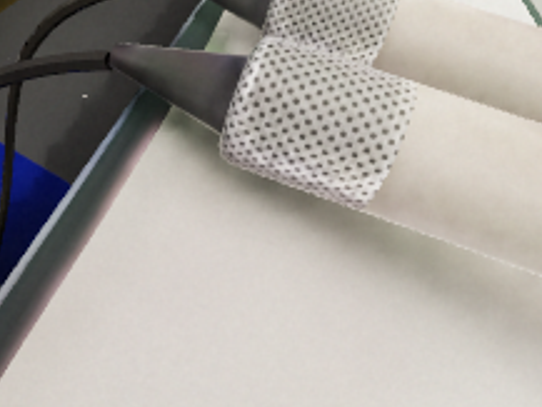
Checking the white hair dryer @ (465,196) against the point at (18,215), the one with less depth is the white hair dryer @ (465,196).
The depth of the point at (76,278) is 11.1 centimeters.
From the viewpoint of this photo, the point at (373,106) is 14.3 centimeters away.
